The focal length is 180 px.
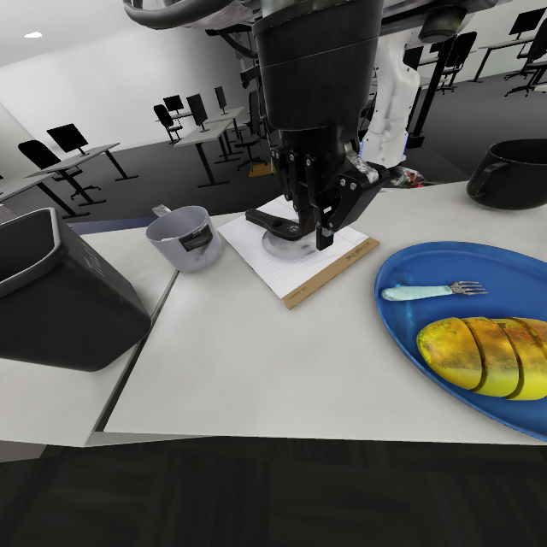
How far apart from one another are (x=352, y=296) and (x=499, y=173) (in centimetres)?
34.2

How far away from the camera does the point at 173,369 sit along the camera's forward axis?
245 mm

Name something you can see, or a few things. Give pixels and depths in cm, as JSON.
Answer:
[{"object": "grey saucepan", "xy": [200, 251], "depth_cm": 34.0}, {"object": "yellow toy bread", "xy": [461, 349], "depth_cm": 17.8}, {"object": "black pot", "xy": [514, 168], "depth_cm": 29.2}, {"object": "black trash bin", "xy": [55, 273], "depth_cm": 17.5}, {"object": "blue plate", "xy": [518, 285], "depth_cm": 24.2}, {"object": "white notepad", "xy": [348, 244], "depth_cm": 34.0}]

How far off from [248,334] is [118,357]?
7.84 inches

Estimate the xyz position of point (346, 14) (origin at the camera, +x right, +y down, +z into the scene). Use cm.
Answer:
(3.5, -12.6, 8.6)

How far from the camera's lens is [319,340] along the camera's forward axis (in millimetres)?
240

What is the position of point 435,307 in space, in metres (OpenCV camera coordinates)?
(0.218, 0.045, 0.240)

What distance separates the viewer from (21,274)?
0.507ft

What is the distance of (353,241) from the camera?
1.123 feet

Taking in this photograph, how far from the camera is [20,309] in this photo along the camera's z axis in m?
0.167

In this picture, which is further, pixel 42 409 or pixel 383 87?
pixel 383 87

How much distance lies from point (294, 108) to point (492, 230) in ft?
1.399

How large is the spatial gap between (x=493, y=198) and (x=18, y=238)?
784mm

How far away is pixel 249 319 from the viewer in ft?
0.909

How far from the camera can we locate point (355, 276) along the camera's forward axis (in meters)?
0.298

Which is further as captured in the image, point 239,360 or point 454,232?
point 454,232

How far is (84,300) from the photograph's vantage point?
20.0 cm

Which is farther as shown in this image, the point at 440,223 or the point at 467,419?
the point at 440,223
